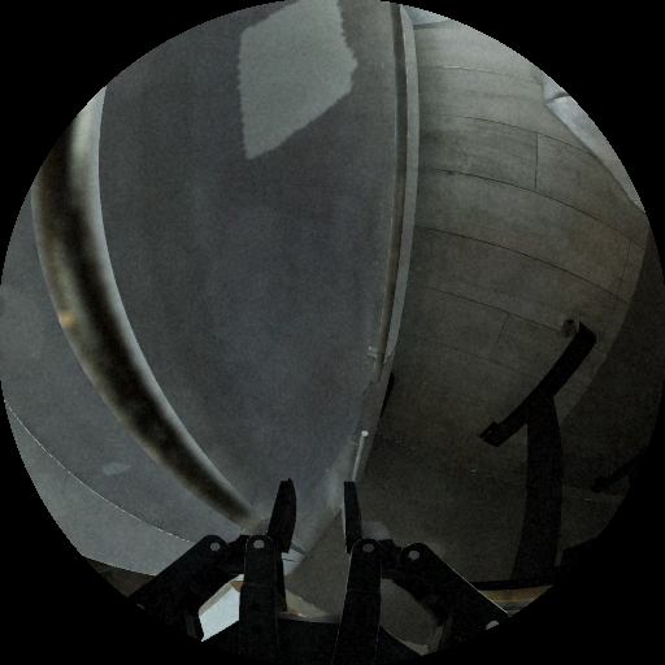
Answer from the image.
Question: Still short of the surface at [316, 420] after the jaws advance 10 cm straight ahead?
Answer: No

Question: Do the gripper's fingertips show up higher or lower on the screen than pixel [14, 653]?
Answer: Higher

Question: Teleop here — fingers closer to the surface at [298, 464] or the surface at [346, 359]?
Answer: surface at [298, 464]

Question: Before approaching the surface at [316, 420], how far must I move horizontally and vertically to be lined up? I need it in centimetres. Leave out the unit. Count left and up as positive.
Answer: +0.6, +0.1

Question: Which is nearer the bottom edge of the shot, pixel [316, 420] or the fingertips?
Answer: The fingertips

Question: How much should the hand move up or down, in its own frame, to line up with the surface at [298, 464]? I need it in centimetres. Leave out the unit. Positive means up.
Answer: -3.8

